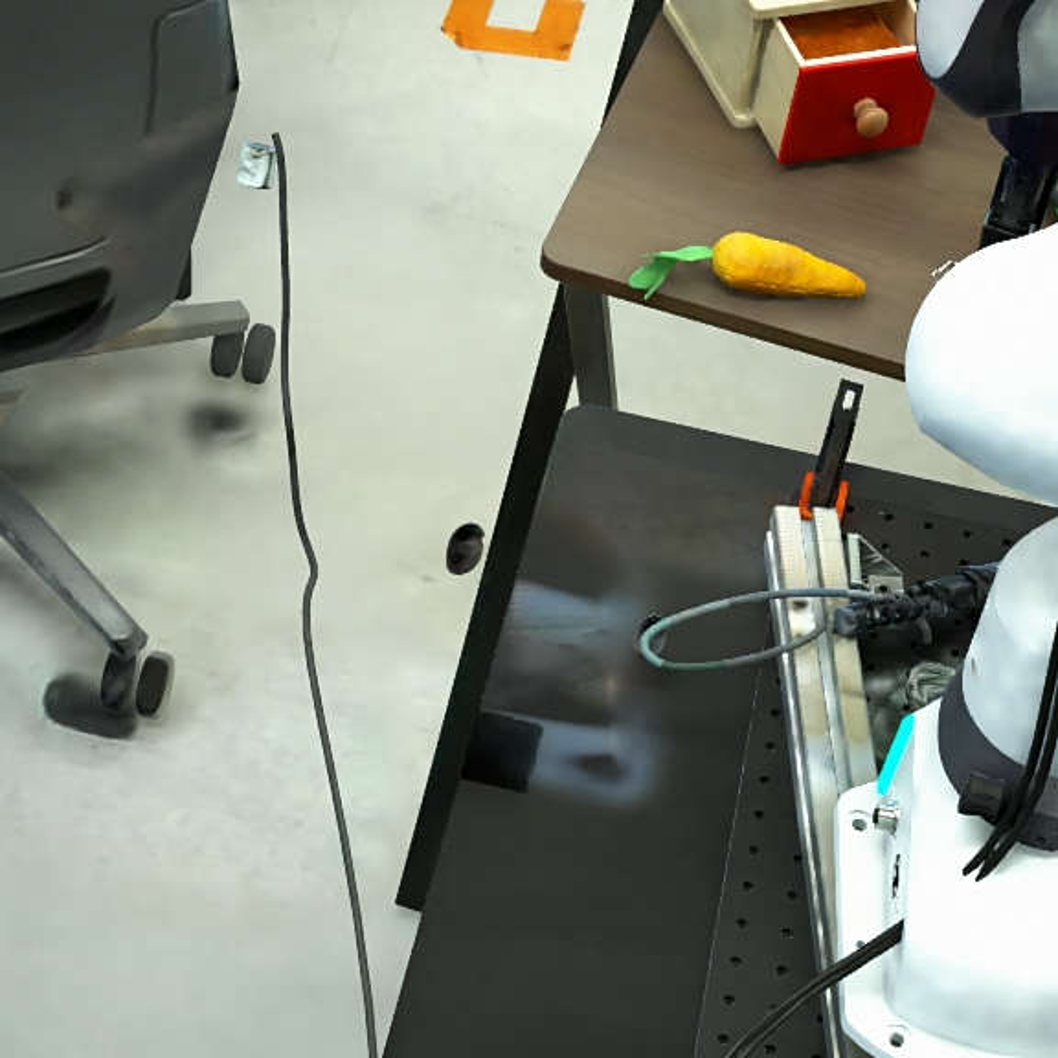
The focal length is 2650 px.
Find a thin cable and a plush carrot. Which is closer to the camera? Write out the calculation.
Thin cable: pixel (647, 651), depth ~ 149.1 cm
Plush carrot: pixel (779, 267), depth ~ 180.4 cm
Comparison: 149.1 < 180.4
Closer to the camera: thin cable
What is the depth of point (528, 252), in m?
2.87
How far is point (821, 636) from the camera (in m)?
1.56
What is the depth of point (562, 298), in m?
2.17
